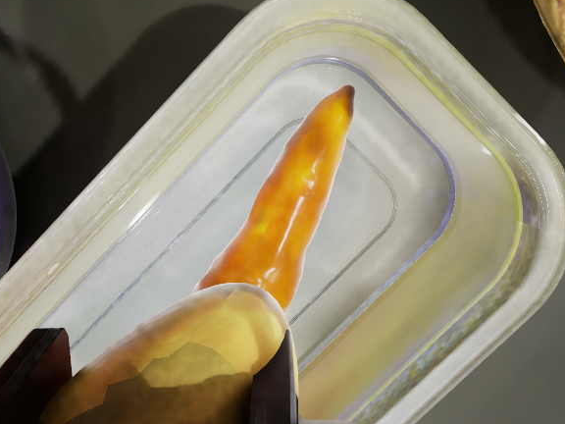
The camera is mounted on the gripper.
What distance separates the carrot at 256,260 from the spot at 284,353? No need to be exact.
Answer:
4 inches
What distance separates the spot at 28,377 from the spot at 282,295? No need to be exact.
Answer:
5 inches
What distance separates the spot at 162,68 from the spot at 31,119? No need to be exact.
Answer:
2 inches
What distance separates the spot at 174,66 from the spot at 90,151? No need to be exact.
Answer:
2 inches
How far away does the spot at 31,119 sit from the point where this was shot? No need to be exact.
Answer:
9 inches
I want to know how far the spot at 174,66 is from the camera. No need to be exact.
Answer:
9 inches
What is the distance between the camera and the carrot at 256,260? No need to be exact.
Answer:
8 inches
